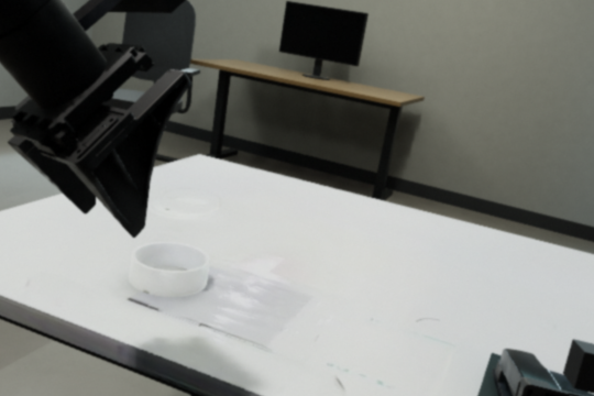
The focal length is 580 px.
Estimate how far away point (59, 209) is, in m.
0.921
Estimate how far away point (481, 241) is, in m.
1.108
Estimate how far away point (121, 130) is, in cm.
38.0
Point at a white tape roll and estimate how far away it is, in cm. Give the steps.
Position in the image: (151, 286)
Opposite edges: (131, 265), (207, 274)
Size in the image = √((207 - 131)² + (274 - 265)²) = 77 px
Actual size ≈ 9.4 cm
Depth = focal length · actual size / size in the image = 580 · 9.4 / 77 = 70.8 cm
